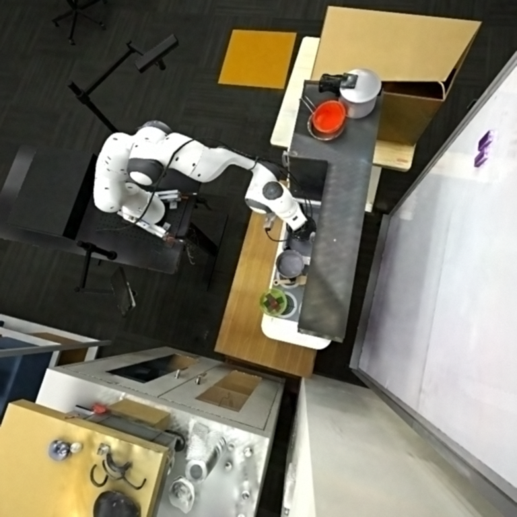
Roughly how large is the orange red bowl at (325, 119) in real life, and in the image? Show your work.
Physical size ~ 11.1 cm
Edges: (321, 131), (336, 101)
Apparent size = sqrt((336 - 321)**2 + (131 - 101)**2) = 34 px
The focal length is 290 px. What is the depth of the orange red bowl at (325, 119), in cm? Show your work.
Depth = focal length * physical size / apparent size = 290 * 11.1 / 34 = 94.7 cm
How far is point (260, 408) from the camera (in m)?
1.28
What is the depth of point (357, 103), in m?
0.95
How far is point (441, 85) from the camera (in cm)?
126.8
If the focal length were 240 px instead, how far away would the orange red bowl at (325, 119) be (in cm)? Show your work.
Depth = focal length * physical size / apparent size = 240 * 11.1 / 34 = 78.4 cm
